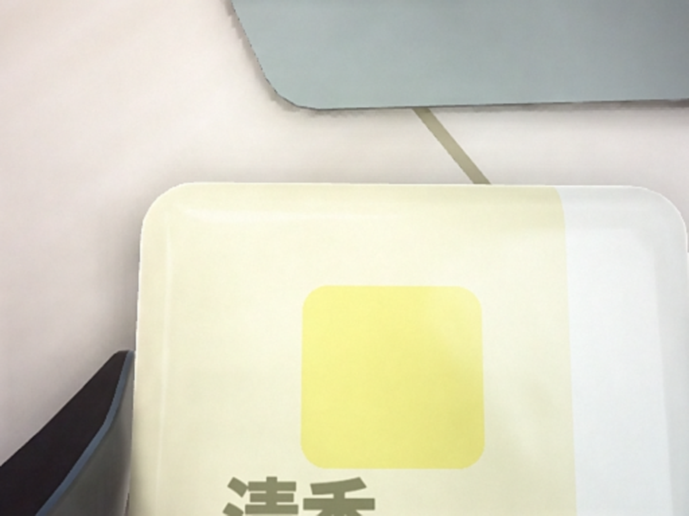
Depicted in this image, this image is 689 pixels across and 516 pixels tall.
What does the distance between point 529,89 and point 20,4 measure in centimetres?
8.5

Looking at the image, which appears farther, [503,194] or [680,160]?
[680,160]

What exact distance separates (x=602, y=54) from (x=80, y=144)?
8.6 centimetres

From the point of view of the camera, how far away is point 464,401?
8.4 cm

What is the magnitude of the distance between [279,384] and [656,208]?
1.99 inches

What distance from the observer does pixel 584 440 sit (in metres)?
0.084

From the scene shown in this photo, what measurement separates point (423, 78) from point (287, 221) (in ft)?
0.140

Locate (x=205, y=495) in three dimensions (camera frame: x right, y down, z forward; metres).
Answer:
(-0.016, 0.027, 0.082)

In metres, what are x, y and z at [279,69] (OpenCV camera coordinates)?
(-0.010, -0.030, 0.116)

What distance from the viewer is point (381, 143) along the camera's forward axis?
118 mm

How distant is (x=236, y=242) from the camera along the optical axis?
0.087m

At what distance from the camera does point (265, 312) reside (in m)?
0.085

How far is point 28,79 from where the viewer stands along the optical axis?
11.8cm

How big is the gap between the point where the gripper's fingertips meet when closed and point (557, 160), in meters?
0.043

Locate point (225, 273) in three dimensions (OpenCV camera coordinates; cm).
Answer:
(-1.4, 0.2, 8.6)

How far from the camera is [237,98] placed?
0.389ft

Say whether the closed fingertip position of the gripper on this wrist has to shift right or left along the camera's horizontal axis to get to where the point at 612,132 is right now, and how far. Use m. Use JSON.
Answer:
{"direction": "right", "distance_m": 0.033}

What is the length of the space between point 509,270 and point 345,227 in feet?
0.067

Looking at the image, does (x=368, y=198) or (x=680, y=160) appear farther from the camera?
(x=680, y=160)

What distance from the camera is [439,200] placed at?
0.291ft

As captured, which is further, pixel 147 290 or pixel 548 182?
pixel 548 182

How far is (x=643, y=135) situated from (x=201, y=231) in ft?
0.249

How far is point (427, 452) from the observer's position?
0.083m

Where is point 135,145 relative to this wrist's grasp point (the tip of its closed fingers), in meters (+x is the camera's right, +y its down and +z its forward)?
(-0.045, -0.035, 0.012)
